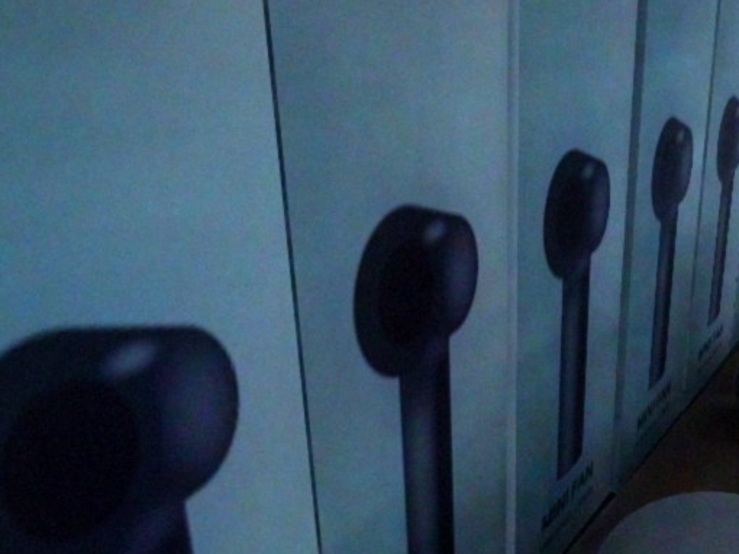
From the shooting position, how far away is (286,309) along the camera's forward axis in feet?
0.397

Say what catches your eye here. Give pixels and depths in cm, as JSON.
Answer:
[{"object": "blue carton", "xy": [562, 279], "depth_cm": 19.8}]

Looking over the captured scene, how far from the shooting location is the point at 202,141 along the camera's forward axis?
10.4 centimetres

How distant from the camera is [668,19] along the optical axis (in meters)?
0.221

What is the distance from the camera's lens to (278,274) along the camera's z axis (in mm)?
119

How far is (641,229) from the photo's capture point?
0.233 metres

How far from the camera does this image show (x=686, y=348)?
0.299 meters

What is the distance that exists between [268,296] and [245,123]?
0.026 m

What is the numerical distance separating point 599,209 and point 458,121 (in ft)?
0.249

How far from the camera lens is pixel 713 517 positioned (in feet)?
0.446

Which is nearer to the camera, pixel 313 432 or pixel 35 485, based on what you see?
pixel 35 485

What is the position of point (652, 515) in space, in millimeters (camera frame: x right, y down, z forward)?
(56, 47, 145)

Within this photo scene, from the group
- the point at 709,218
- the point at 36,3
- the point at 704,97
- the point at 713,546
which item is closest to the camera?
the point at 36,3

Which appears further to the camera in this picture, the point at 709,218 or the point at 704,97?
the point at 709,218

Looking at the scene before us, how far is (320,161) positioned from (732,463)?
20.4 cm

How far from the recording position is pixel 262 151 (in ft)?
0.368

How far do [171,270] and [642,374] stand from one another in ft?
0.657

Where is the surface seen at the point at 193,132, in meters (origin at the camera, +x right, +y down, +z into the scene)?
(-0.023, -0.019, 0.102)
